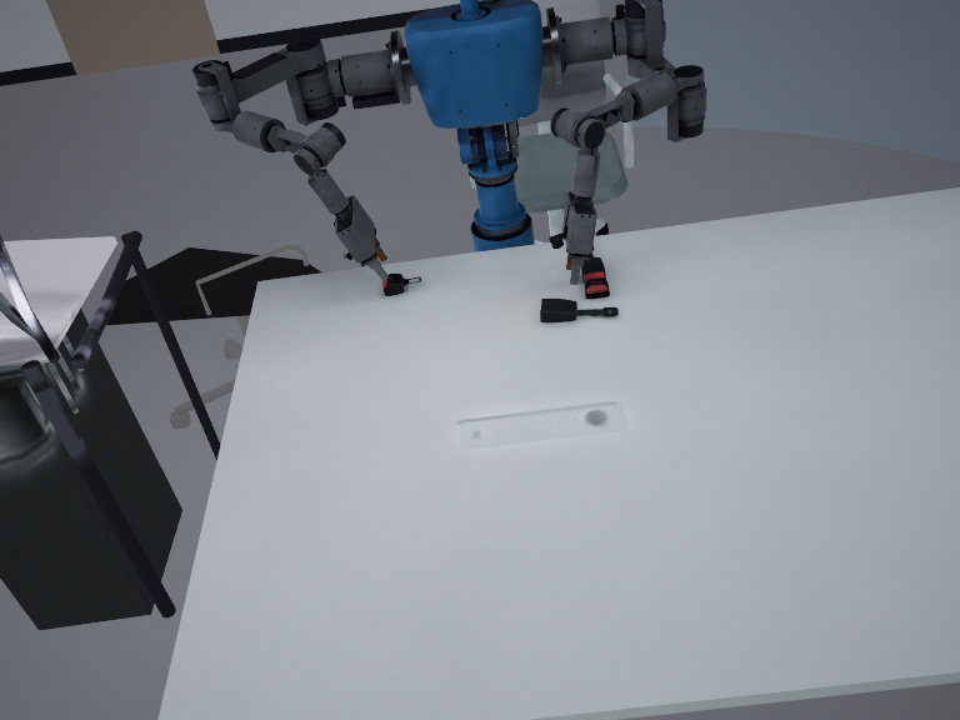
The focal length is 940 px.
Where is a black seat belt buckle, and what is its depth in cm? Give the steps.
Position in the image: (548, 313)
Endpoints: (540, 310), (618, 310)
Size in pixels = 618 - 540 = 78 px
True size ≈ 16.3 cm
Distance from the camera = focal length × true size / size in pixels = 940 × 16.3 / 78 = 196.4 cm
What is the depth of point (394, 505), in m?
1.618
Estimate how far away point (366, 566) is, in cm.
152.2
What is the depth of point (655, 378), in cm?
178.1
